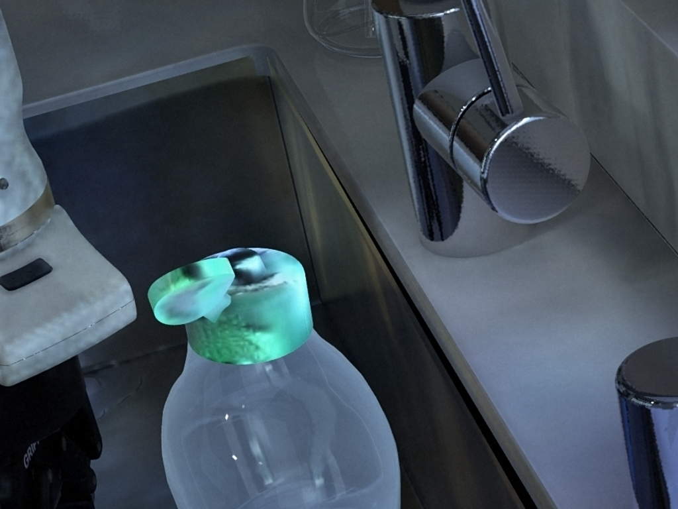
> Distance, point (123, 365) to point (290, 238), in m? A rough figure will do. Digits only.
0.1
> Which of these is closer to the viewer: point (379, 280) or point (277, 244)?
point (379, 280)
> At what distance from the camera does point (121, 147) appear, in m? A rough figure will do. Digits only.
1.3
> How far away from the viewer does point (123, 365) sit, in m? A rough figure will do. Digits only.
1.3
> From where this photo was taken, how far away is point (290, 238), in m? A rough figure will do. Digits only.
1.3
